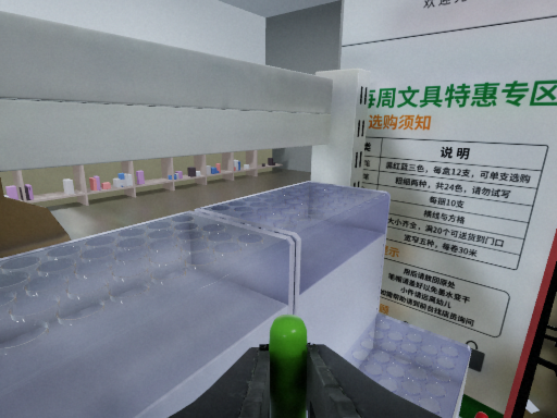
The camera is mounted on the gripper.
Distance of the surface at (113,75) from the lens?
(A) 10.3 cm (B) 6.2 cm (C) 16.9 cm (D) 27.9 cm
-> C
Camera-to-surface at (260,80) range?
(A) 25.1 cm (B) 52.2 cm (C) 108.5 cm
-> A
From this vantage point, how far off is the surface at (372,246)?
(A) 13.2 cm (B) 27.6 cm (C) 3.0 cm (D) 6.3 cm
-> B
Which sits closer to the camera, the surface at (504,403) or the surface at (161,105), in this frame?
(A) the surface at (161,105) (B) the surface at (504,403)
-> A
